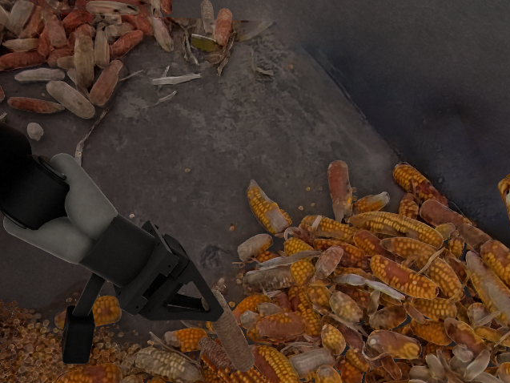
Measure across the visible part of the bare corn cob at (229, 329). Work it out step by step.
Real size ≈ 2.4 cm
Edge pixels: (217, 336), (238, 325)
Size in the image = sqrt((238 - 217)^2 + (336 - 325)^2) = 24 px
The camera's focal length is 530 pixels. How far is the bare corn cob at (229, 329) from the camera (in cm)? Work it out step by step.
Distance = focal length * real size / size in the image = 530 * 2.4 / 24 = 53.0 cm
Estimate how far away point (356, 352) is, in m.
0.719
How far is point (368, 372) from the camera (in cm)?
72.7
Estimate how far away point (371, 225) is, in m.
0.797
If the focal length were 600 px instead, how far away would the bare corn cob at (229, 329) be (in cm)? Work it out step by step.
Distance = focal length * real size / size in the image = 600 * 2.4 / 24 = 60.0 cm
